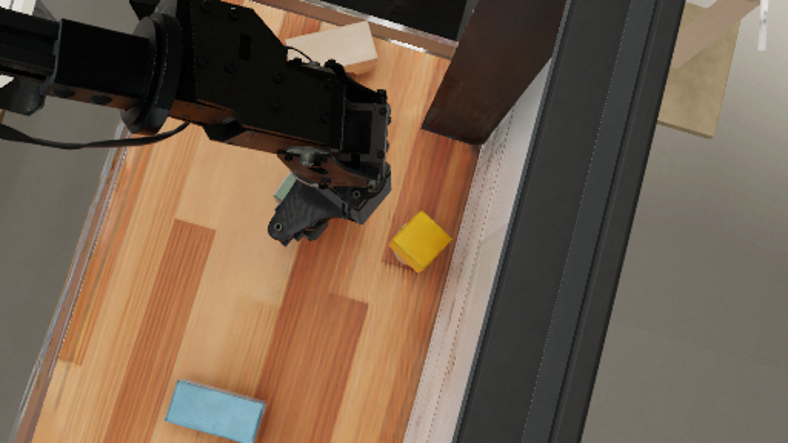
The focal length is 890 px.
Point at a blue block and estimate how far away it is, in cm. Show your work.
Location: (239, 423)
Edges: (171, 398), (260, 423)
Span in pixels = √((260 − 171)² + (423 − 398)²) = 92 px
Real span ≈ 6.2 cm
Distance = focal length × real span ÷ span in pixels = 890 × 6.2 ÷ 92 = 60.0 cm
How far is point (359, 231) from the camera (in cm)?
64.9
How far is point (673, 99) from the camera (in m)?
1.23
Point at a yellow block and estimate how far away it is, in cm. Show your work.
Location: (411, 240)
Edges: (403, 258), (437, 224)
Span in pixels = √((437 − 403)² + (258 − 224)²) = 48 px
Real span ≈ 3.2 cm
Distance = focal length × real span ÷ span in pixels = 890 × 3.2 ÷ 48 = 59.3 cm
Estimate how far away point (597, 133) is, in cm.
29.1
